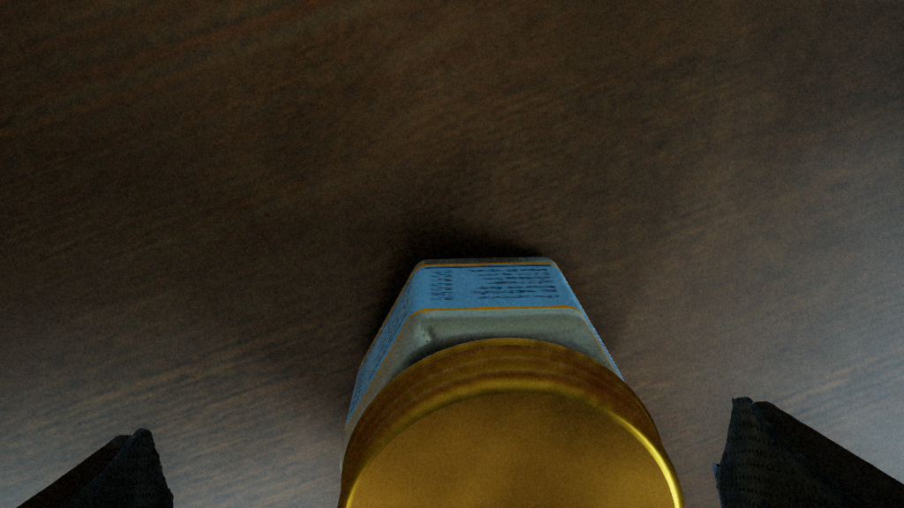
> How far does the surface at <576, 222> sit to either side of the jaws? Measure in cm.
2.3 right
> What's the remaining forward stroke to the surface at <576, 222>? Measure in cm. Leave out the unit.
4.1
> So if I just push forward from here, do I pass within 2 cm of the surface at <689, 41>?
No.
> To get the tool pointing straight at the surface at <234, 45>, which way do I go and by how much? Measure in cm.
3.2 left; 4.1 up
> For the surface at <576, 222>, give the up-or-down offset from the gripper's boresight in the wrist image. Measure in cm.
1.3 up
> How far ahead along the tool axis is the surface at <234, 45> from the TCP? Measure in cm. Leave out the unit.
4.9
